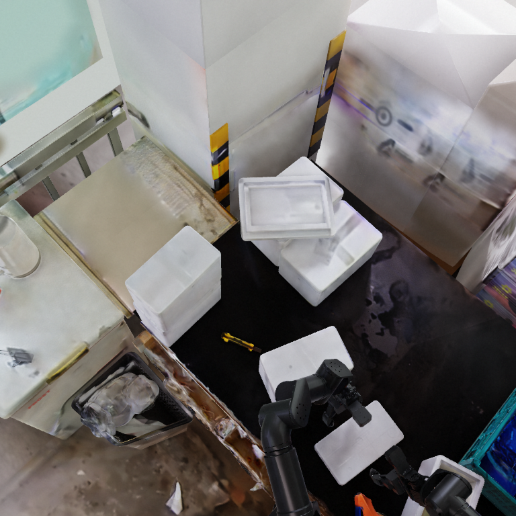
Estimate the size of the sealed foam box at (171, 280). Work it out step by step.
Physical span ≈ 31.7 cm
Endpoints: (141, 310), (210, 243)
Apparent span = √((210 - 141)² + (310 - 243)²) = 96 px
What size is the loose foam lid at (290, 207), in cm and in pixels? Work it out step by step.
Physical span ≈ 34.2 cm
Endpoints: (239, 209), (332, 206)
Apparent span = √((332 - 239)² + (209 - 206)²) = 93 px
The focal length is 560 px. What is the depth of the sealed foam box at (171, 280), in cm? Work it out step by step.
Depth = focal length × physical span / apparent span = 560 × 31.7 / 96 = 184.9 cm
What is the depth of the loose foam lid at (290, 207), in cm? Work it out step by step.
Depth = focal length × physical span / apparent span = 560 × 34.2 / 93 = 205.9 cm
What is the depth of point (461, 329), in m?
2.156
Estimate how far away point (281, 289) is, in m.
2.199
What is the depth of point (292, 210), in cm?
206.7
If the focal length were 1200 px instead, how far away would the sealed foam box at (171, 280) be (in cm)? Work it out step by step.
Depth = focal length × physical span / apparent span = 1200 × 31.7 / 96 = 396.2 cm
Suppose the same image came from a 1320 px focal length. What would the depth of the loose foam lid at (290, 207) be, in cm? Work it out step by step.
Depth = focal length × physical span / apparent span = 1320 × 34.2 / 93 = 485.4 cm
